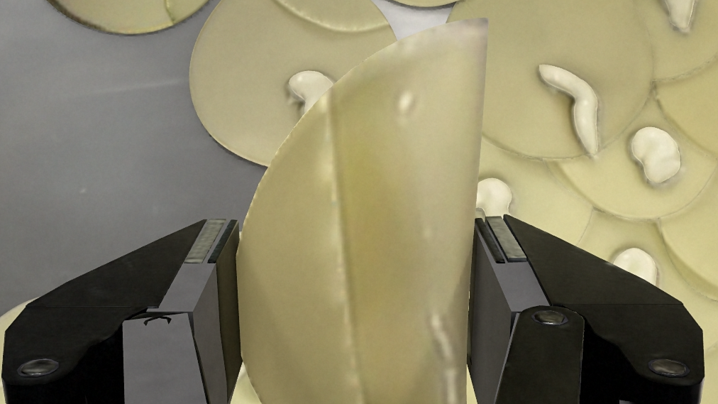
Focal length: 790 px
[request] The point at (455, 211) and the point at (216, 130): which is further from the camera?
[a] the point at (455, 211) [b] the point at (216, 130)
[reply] b
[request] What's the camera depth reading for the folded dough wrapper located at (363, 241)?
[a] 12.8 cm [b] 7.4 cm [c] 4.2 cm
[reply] a
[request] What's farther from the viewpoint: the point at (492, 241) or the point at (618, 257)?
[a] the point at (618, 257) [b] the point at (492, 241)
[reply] a
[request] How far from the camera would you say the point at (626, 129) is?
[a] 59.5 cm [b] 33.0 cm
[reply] b
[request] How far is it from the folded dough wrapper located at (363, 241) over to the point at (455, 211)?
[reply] 1.6 cm
